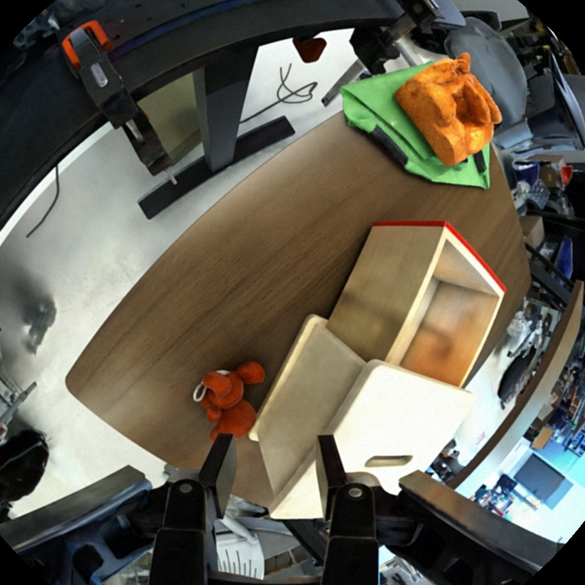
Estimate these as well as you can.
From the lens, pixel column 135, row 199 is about 29.7 inches away.
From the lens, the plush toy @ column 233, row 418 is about 7.9 inches away.
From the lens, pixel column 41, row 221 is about 25.0 inches away.
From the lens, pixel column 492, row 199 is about 11.2 inches away.
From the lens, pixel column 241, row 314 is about 8.7 inches away.
